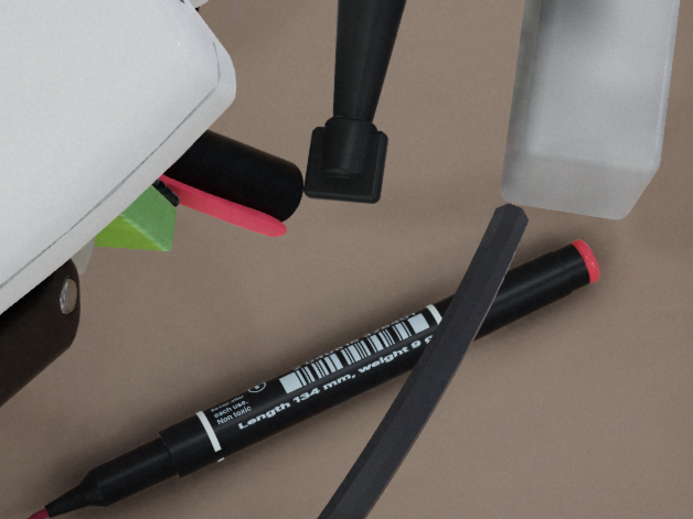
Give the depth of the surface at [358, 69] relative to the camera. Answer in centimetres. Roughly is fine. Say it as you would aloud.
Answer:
thirty-nine centimetres
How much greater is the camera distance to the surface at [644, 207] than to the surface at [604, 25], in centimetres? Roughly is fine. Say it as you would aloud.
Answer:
thirty-six centimetres
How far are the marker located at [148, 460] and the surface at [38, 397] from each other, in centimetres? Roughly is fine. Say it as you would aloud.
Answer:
three centimetres
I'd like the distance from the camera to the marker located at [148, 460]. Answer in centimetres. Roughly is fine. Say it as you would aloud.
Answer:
seventy centimetres
